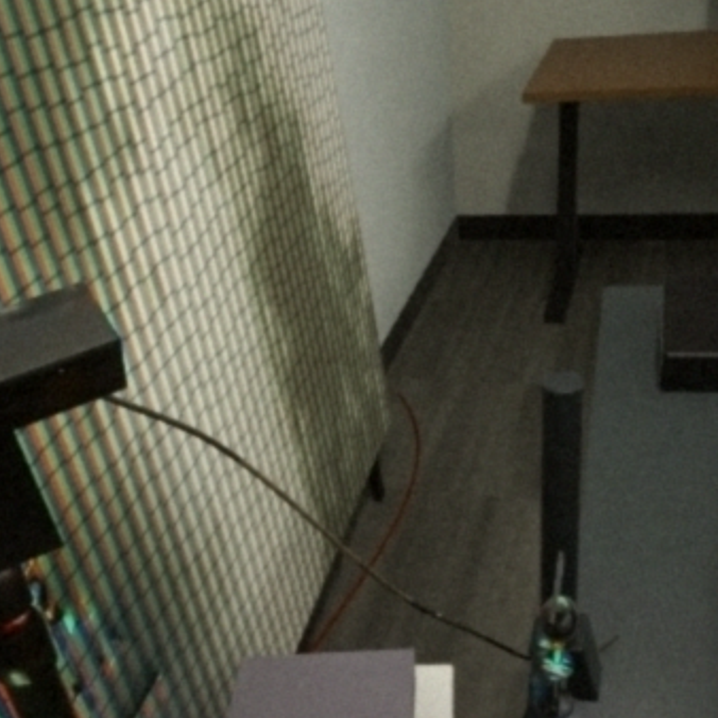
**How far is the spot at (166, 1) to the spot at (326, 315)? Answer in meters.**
~0.75 m

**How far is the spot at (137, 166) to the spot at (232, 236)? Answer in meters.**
~0.30 m

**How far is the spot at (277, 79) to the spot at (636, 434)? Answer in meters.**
~0.98 m

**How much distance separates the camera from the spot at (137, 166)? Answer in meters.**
~1.32 m

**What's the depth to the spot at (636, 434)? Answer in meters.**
~1.22 m

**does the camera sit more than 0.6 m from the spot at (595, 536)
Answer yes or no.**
yes

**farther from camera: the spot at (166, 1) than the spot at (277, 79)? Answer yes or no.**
no

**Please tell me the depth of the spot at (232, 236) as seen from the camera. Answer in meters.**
~1.60 m

